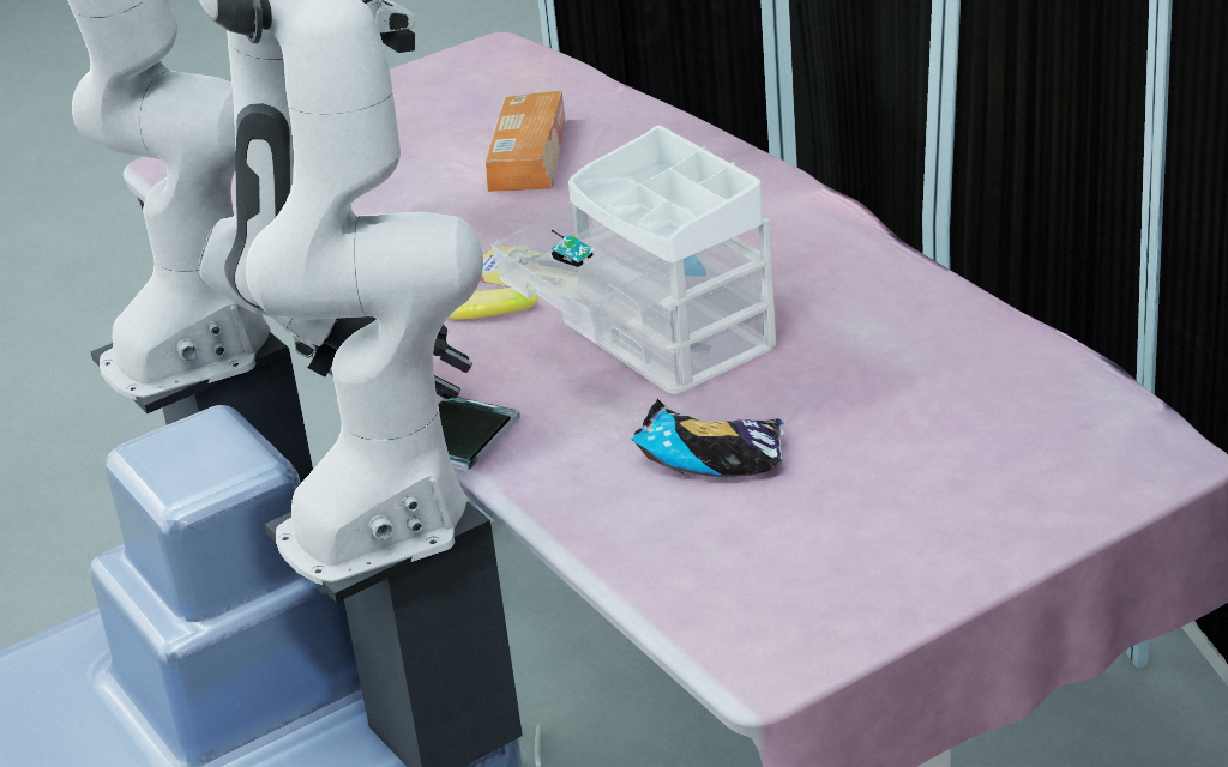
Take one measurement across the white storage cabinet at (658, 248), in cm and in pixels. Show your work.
Real span ≈ 31.1 cm
Opposite edges: (569, 188), (775, 327)
Span in the image = √((775 - 569)² + (327 - 188)²) = 249 px
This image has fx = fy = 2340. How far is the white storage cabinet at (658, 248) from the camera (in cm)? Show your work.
Depth = focal length × real span / span in the image = 2340 × 31.1 / 249 = 292.3 cm
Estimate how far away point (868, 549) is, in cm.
259.4
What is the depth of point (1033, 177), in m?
3.363
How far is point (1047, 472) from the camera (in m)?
2.682
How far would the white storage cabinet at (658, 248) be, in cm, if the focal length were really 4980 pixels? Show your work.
Depth = focal length × real span / span in the image = 4980 × 31.1 / 249 = 622.0 cm
